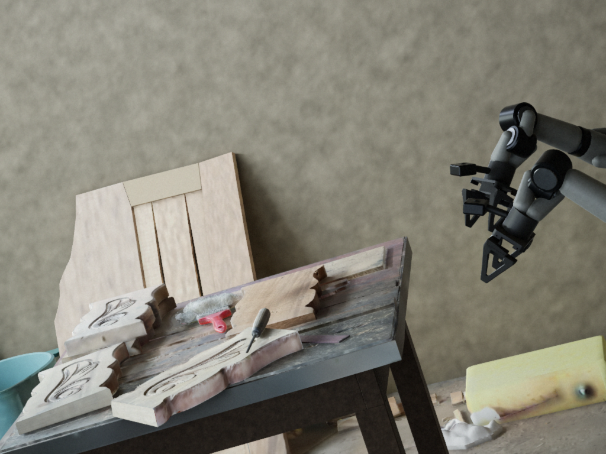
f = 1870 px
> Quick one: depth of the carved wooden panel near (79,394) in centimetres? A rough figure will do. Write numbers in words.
three hundred sixty-two centimetres
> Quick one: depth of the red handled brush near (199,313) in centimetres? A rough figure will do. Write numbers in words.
four hundred two centimetres
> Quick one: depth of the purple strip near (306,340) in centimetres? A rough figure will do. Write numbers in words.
three hundred fifty-nine centimetres
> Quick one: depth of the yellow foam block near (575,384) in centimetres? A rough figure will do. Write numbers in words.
five hundred fifteen centimetres
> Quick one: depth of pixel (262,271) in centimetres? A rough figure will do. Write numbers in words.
five hundred eighty centimetres
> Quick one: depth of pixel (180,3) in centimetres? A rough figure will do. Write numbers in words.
five hundred sixty-two centimetres
